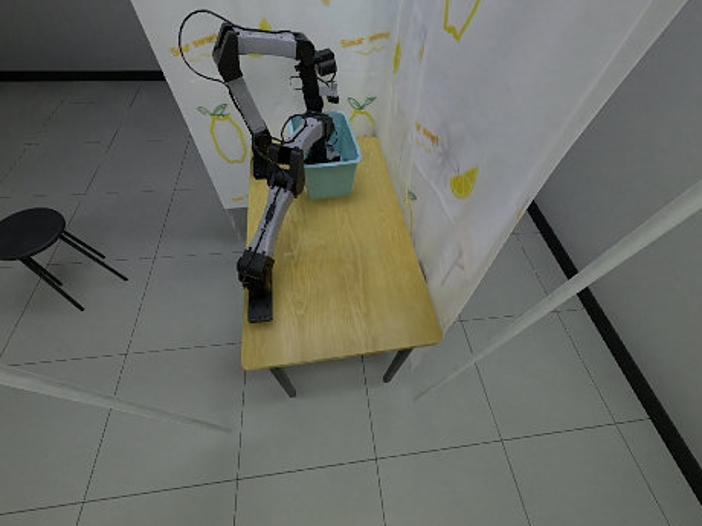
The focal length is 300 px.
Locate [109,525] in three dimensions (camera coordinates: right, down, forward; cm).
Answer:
(-94.9, 102.8, 116.1)

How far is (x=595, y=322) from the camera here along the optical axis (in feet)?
5.640

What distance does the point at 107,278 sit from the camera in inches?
69.09

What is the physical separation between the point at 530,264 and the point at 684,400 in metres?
0.934

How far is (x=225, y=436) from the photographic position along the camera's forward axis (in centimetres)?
134.0

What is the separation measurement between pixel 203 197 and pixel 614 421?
2.767m

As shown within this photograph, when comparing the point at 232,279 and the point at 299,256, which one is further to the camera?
the point at 232,279

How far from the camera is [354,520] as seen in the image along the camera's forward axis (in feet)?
3.933

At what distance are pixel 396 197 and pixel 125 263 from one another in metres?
1.697

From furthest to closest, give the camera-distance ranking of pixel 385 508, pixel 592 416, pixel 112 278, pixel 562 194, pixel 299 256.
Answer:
pixel 562 194 → pixel 112 278 → pixel 592 416 → pixel 385 508 → pixel 299 256

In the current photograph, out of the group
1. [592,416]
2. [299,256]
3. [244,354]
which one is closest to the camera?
[244,354]

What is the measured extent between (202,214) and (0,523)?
1.658 m

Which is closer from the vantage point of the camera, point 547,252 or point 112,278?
point 112,278

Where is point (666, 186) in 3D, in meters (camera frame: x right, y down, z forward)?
(1.432, -0.348, 1.338)

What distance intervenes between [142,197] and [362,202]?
1.814 meters

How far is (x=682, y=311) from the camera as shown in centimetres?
130.5

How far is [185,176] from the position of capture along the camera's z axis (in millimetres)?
2260

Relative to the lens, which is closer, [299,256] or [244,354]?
[244,354]

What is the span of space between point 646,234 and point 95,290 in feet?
7.484

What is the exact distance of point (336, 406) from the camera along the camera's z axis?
56.28 inches

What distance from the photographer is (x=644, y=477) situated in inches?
52.06

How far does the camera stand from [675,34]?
126.9cm

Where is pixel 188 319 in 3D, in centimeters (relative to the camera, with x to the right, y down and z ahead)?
(-89.8, 31.1, 163.8)
